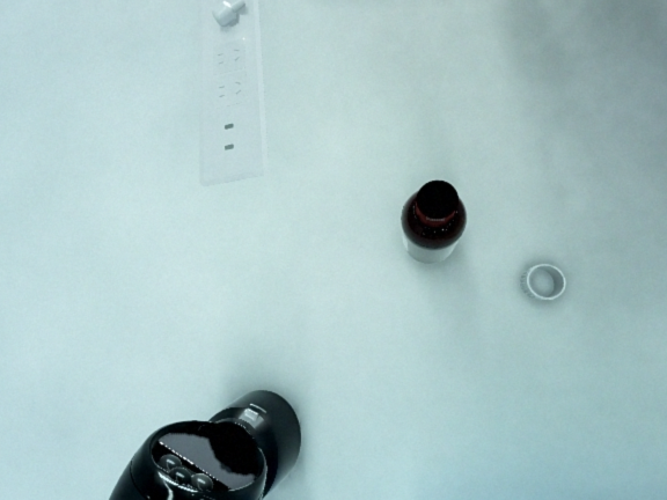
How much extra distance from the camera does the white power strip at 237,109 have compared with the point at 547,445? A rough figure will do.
6 inches
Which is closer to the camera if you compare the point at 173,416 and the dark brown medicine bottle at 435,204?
The dark brown medicine bottle at 435,204
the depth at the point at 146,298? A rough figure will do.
14 inches
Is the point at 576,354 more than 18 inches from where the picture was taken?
No
